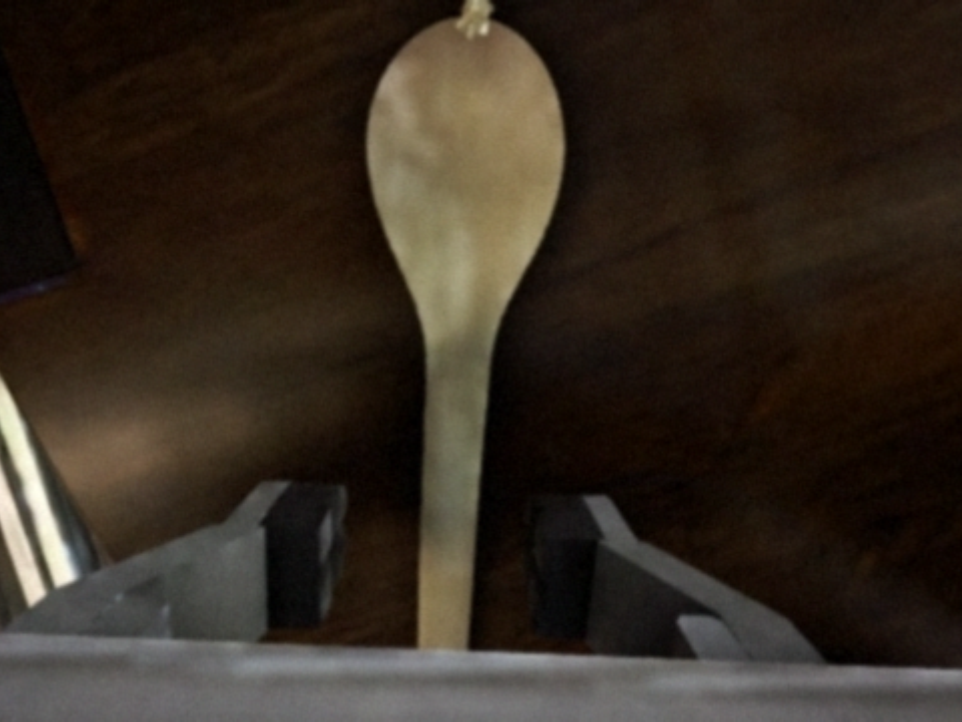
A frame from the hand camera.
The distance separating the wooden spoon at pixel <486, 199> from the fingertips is 6.5 cm.
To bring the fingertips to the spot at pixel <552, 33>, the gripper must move 2.4 cm to the right, 9.5 cm up and 2.4 cm forward.
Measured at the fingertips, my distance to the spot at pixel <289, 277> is 5.8 cm.
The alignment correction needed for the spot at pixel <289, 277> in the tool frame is 3.1 cm to the left and 4.6 cm up.
